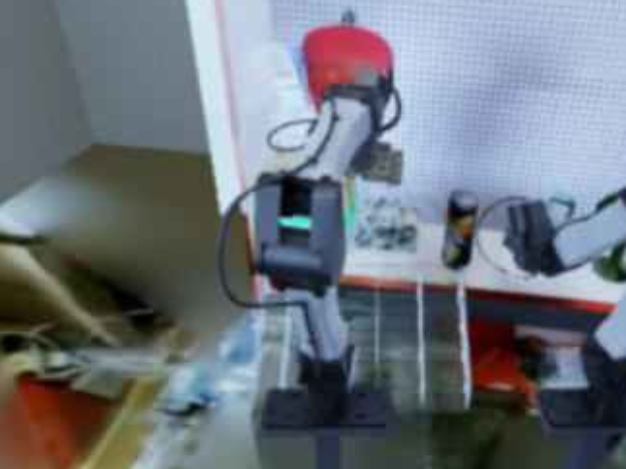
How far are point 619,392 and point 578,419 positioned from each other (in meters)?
0.082

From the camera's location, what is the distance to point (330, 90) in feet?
2.307

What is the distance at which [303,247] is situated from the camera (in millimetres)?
572

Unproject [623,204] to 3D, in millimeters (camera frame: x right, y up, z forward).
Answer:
(419, 40, 630)

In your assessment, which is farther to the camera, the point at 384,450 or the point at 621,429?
the point at 384,450

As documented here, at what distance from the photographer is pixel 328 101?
0.680m

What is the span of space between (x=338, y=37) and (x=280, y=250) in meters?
0.676

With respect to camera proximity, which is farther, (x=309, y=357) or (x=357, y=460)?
(x=357, y=460)

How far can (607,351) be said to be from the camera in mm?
719

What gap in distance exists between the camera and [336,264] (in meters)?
0.579

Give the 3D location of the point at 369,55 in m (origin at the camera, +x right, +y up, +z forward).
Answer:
(0.121, 0.390, 1.082)

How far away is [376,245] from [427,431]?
0.434m

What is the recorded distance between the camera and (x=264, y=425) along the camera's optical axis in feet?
2.746

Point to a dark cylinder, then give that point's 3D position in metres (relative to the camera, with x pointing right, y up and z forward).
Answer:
(460, 212), at (0.316, 0.048, 1.060)

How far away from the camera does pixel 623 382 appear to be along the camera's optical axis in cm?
74.8

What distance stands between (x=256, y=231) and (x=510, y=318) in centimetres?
109.6

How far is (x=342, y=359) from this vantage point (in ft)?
2.496

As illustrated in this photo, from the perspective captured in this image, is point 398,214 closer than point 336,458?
No
